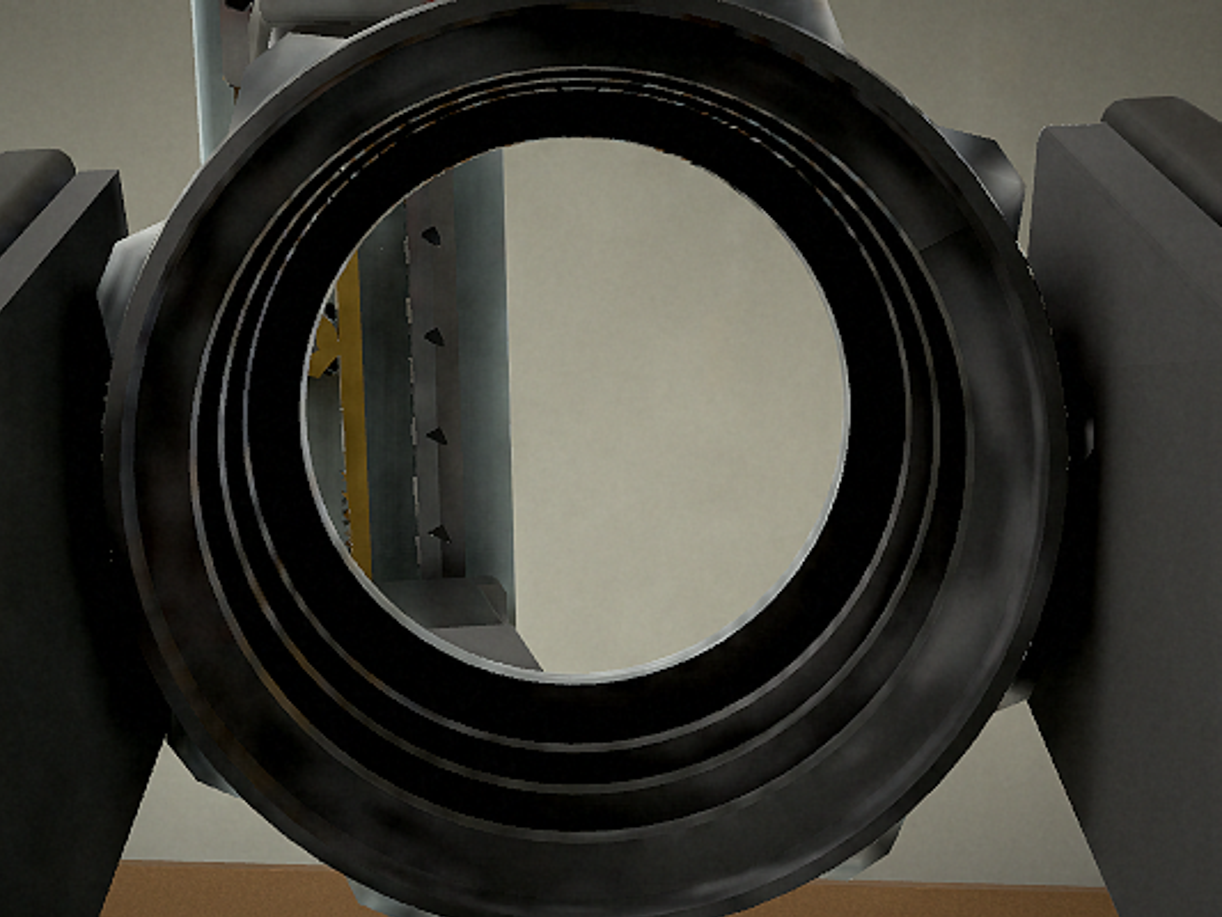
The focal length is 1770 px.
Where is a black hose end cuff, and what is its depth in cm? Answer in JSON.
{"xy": [934, 535], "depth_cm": 8.6}
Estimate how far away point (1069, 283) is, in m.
0.080
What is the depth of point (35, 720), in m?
0.072
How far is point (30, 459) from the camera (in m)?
0.072
